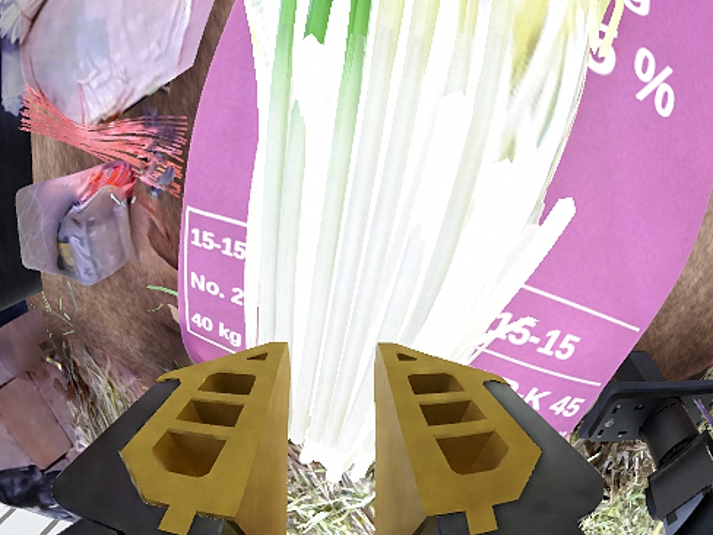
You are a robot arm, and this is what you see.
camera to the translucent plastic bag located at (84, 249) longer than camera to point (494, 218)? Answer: yes
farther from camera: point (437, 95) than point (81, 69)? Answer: no
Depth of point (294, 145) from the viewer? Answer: 11.6cm
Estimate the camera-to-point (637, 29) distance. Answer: 11.2cm
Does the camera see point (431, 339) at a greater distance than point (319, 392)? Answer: no
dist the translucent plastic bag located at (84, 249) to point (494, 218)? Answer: 53.4cm
